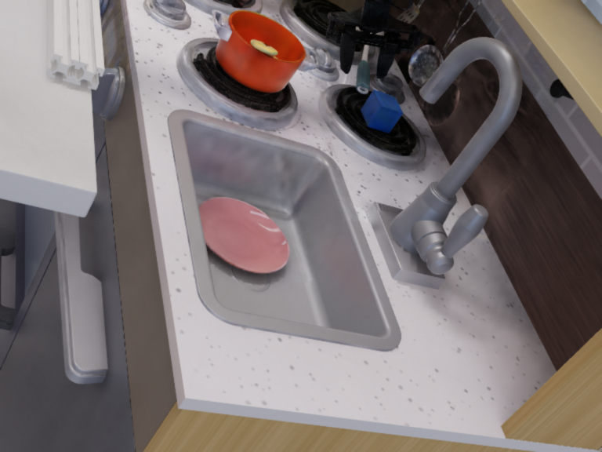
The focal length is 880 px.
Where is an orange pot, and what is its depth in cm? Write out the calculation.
Pixel: (252, 75)
Edge pixels: (212, 17), (292, 77)
Span in the image = √((292 - 212)² + (77 - 17)²) = 100 px
Physical span ≈ 9.7 cm
Distance = focal length × physical span / span in the image = 880 × 9.7 / 100 = 85.4 cm
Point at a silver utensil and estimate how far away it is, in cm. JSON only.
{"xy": [411, 69], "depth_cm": 100.9}
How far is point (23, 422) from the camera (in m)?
0.943
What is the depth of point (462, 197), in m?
0.975
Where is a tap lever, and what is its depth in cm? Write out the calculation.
Pixel: (467, 229)
Edge pixels: (441, 253), (485, 208)
Span in the image = √((485 - 441)² + (253 - 208)²) = 63 px
Physical span ≈ 5.6 cm
Distance = focal length × physical span / span in the image = 880 × 5.6 / 63 = 78.2 cm
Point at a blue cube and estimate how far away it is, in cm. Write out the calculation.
Pixel: (380, 114)
Edge pixels: (366, 101), (397, 122)
Span in the image = √((397 - 366)² + (122 - 101)²) = 37 px
Physical span ≈ 4.1 cm
Distance = focal length × physical span / span in the image = 880 × 4.1 / 37 = 97.5 cm
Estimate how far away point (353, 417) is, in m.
0.638
